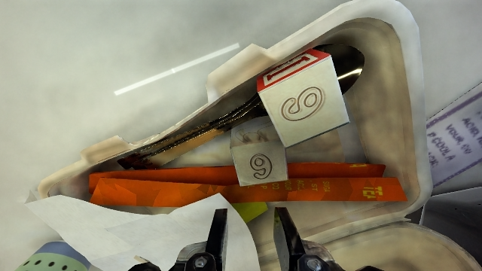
Looking down from my wrist, is point [23, 92] off to my left?

yes

What's the left/right, up/down, in/out move that gets the jaws onto point [181, 102] in metres?

left 0.045 m, up 0.073 m and forward 0.020 m

Could you tell me the side and height adjustment to line the gripper up with point [453, 56] in metres?

right 0.117 m and up 0.100 m

Point [23, 92] — how far ahead of the fingertips along the approach axis in metres?

approximately 0.017 m

